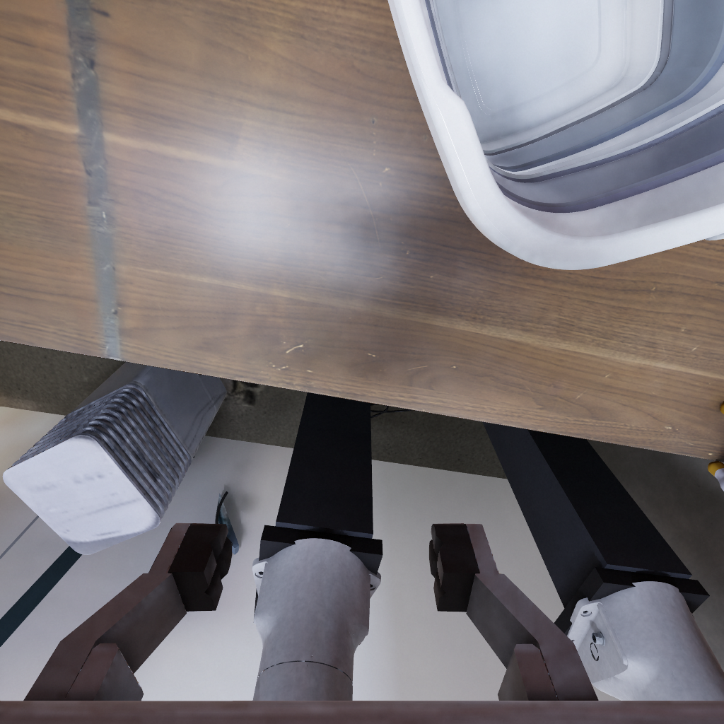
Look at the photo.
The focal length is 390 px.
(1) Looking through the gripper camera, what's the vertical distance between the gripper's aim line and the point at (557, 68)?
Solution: Up: 6.4 in.
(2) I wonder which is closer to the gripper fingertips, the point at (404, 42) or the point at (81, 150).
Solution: The point at (404, 42).
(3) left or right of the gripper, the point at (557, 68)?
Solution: Right.
